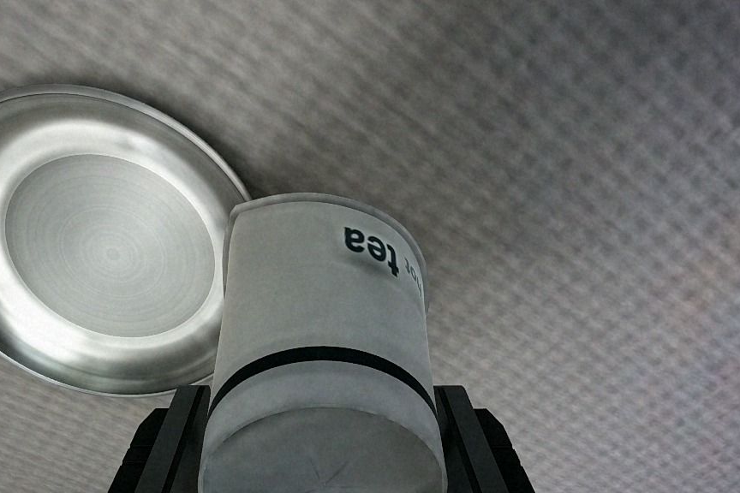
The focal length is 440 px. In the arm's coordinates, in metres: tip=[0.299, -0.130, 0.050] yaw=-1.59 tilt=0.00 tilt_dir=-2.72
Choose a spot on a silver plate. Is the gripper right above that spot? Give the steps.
Silver plate: pixel (1, 196)
Going straight down, the gripper lands at: (319, 257)
Error right in the image ≈ -0.126 m
Error up in the image ≈ 0.029 m
Image right, in the arm's axes = (cos(yaw), sin(yaw)) = (cos(-1.59), sin(-1.59)) = (-0.019, -1.000)
Image up, in the arm's axes = (-sin(yaw), cos(yaw)) = (1.000, -0.019)
Move = error right × image right + error up × image up = -0.126 × (-0.019, -1.000) + 0.029 × (1.000, -0.019) = (0.031, 0.125) m
Target = tip + move = (0.299, -0.130) + (0.031, 0.125) = (0.330, -0.005) m
Length of the move = √(0.031² + 0.125²) = 0.129 m
Lined up (within 0.02 m)? 0.129 ≥ 0.02, so no
